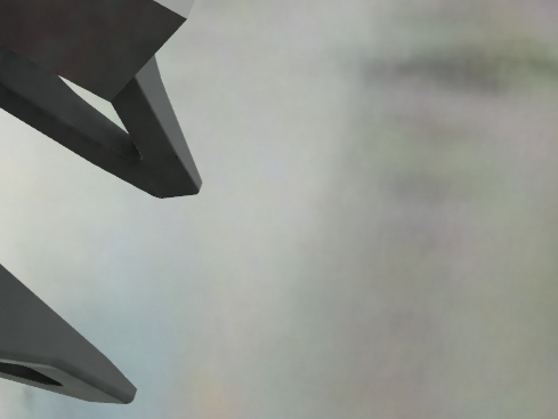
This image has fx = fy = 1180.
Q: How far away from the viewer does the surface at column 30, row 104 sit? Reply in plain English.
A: It's about 253 mm away.
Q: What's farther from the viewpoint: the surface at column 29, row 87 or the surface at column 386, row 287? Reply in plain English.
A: The farther one is the surface at column 386, row 287.
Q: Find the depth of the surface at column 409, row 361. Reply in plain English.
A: About 540 mm from the camera.
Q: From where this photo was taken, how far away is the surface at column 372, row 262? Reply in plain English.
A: Looks like 509 mm.
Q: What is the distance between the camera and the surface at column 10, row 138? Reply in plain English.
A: Looks like 492 mm.
